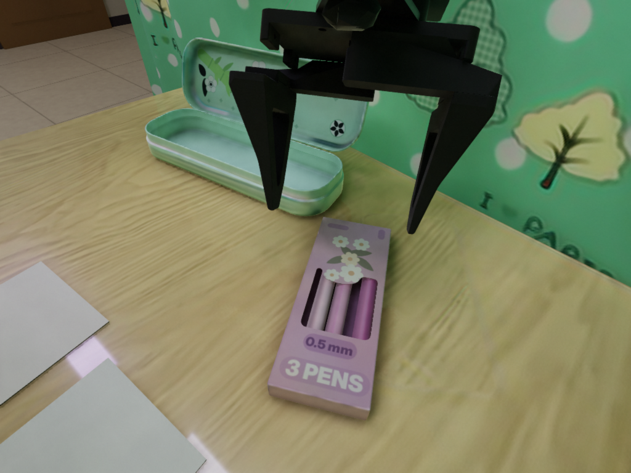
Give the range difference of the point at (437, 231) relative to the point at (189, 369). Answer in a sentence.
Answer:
Compared with the point at (189, 369), the point at (437, 231) is farther from the lens by 9.3 centimetres.
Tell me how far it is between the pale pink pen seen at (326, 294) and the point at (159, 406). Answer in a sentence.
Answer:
The pale pink pen seen at (326, 294) and the point at (159, 406) sit about 11.7 centimetres from each other.
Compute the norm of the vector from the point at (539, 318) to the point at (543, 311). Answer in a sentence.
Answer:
A straight line from the point at (539, 318) to the point at (543, 311) would be 0.8 centimetres long.
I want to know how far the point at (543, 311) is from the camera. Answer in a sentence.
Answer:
The camera is separated from the point at (543, 311) by 24.5 centimetres.
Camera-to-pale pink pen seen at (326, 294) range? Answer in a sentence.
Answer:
The distance between the camera and the pale pink pen seen at (326, 294) comes out to 23.2 centimetres.
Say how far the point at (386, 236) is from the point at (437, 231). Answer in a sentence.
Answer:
From the point at (386, 236) to the point at (437, 231) it is 6.1 centimetres.
